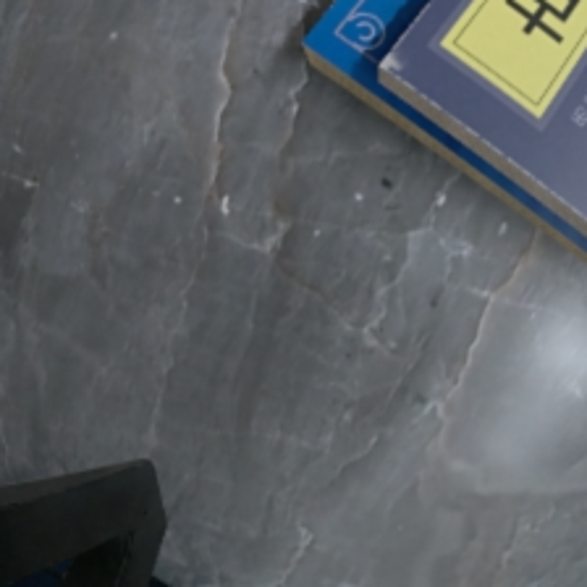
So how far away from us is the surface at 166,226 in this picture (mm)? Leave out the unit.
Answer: 146
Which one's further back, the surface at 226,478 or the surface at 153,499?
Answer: surface at 226,478
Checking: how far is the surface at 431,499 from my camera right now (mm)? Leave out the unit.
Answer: 146
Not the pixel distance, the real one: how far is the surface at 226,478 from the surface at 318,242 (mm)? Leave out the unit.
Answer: 78
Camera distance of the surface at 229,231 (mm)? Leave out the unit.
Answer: 143
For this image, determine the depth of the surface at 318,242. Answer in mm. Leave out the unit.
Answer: 140
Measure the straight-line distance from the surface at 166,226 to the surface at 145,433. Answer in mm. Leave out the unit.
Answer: 64
